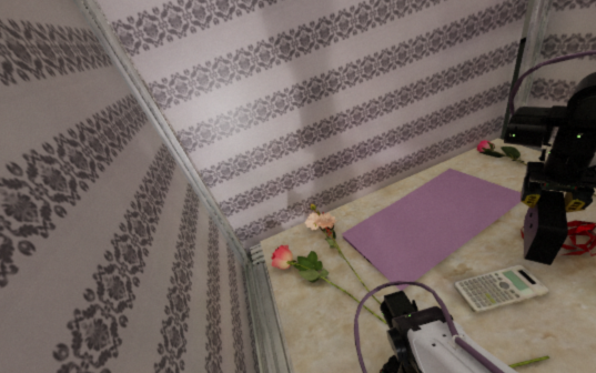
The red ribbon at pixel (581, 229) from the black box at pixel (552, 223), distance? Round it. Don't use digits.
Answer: twenty-nine centimetres
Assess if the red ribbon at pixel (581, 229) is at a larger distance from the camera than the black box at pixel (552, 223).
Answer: yes
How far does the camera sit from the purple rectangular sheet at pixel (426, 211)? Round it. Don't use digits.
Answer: eighty-seven centimetres
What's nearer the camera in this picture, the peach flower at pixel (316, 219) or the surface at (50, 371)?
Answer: the surface at (50, 371)
